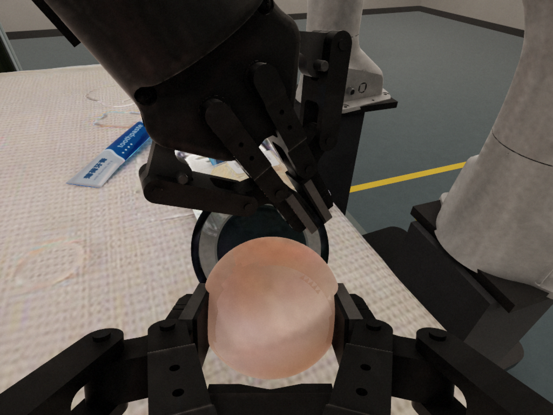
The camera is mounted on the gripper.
How much distance separates the camera from the spot at pixel (161,94)? In centimeters, please. 13.8
Depth check: which is nearer the camera, the spot at pixel (486,229) or the spot at pixel (226,278)? spot at pixel (226,278)
Is the spot at pixel (179,120) out past 20 centimeters from the camera? nope
distance from the spot at pixel (179,120) to the spot at pixel (347,243)? In centimeters, please. 32.3
Of the two, the spot at pixel (543,263) and the spot at pixel (299,249), which is closest to the camera? spot at pixel (299,249)
